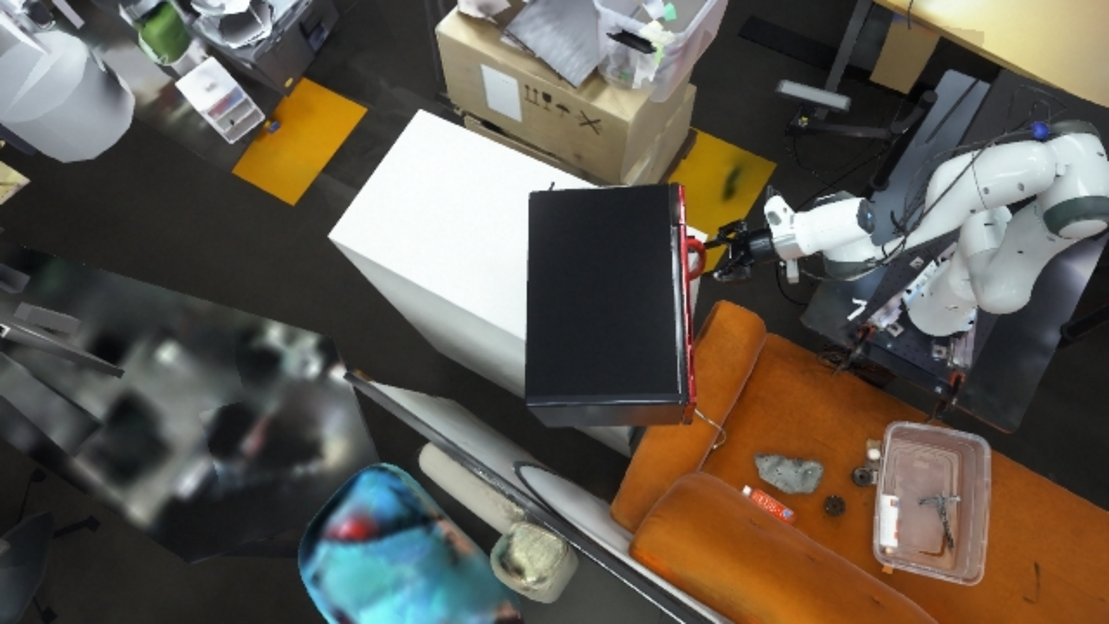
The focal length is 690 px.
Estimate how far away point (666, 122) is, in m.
2.55
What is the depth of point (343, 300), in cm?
299.2
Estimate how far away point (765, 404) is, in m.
2.17
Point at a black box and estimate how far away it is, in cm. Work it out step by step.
Position in the image: (595, 359)
Edges: (616, 185), (616, 425)
Apparent span = 425 - 185 = 240 px
True span ≈ 51.4 cm
Distance = focal length * true span / apparent span = 690 * 51.4 / 240 = 147.8 cm
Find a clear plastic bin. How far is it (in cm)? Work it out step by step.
Position in the image: (908, 474)
Edges: (925, 575), (941, 428)
Apparent span = sqrt((941 - 925)^2 + (575 - 428)^2) = 148 px
True span ≈ 40.2 cm
Distance = focal length * true span / apparent span = 690 * 40.2 / 148 = 187.4 cm
